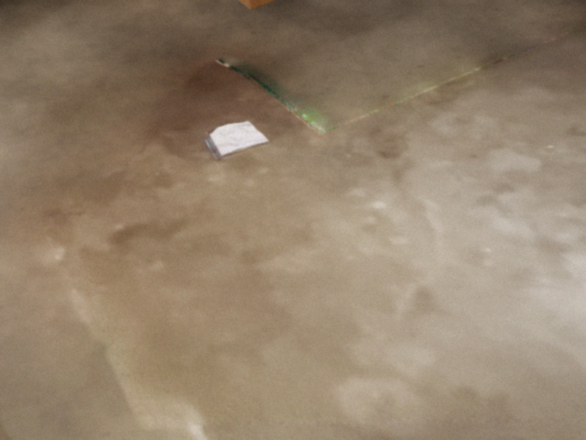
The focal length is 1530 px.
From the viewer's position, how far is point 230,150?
74.38 inches

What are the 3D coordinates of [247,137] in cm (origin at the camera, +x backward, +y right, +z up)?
(-191.1, -5.7, 10.3)

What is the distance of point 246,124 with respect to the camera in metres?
1.929

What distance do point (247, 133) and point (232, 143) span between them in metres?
0.028

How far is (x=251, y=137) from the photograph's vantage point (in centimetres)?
191.0

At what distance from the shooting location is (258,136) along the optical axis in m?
1.911

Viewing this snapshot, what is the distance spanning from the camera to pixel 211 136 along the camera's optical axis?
6.290 ft

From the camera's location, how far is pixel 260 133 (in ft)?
6.283

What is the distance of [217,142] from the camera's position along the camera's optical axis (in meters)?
1.903

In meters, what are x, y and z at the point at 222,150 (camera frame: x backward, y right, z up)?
(-1.889, -0.086, 0.085)

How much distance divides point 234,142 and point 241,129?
0.99 inches

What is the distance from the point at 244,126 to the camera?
6.311 feet

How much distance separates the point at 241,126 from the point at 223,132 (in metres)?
0.023

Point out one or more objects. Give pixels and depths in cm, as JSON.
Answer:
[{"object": "white paper scrap", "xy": [237, 138], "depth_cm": 190.7}]
